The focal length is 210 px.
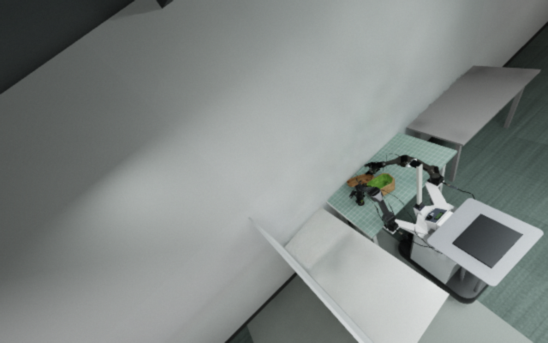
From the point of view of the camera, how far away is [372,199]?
1.669 m

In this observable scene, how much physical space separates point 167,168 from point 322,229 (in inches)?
61.20

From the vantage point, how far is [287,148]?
5.522 feet

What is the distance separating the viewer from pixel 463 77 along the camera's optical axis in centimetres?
250.9

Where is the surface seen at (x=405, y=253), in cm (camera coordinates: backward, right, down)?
(-215.2, 136.2, 84.7)

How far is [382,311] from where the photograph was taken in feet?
4.988

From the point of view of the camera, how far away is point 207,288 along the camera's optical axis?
1.930 m

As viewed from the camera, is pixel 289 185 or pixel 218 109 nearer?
pixel 218 109

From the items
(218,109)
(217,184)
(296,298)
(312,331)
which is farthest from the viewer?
(296,298)

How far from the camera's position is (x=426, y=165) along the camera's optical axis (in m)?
1.786

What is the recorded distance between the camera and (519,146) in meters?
2.458

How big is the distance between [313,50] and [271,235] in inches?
64.22

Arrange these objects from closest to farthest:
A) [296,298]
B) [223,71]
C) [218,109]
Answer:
1. [223,71]
2. [218,109]
3. [296,298]

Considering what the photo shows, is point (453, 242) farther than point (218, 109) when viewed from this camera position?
Yes

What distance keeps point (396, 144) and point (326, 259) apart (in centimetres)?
149.5

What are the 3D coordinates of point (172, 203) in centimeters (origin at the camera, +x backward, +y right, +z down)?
(-138.2, -67.5, 21.4)

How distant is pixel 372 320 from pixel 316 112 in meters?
1.610

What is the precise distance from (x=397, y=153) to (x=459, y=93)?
106.3 centimetres

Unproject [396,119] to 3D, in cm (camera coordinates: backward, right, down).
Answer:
(-230.4, 135.4, -57.5)

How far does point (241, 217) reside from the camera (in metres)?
1.758

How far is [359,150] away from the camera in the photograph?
2.203 meters

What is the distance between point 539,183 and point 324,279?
248.5 centimetres
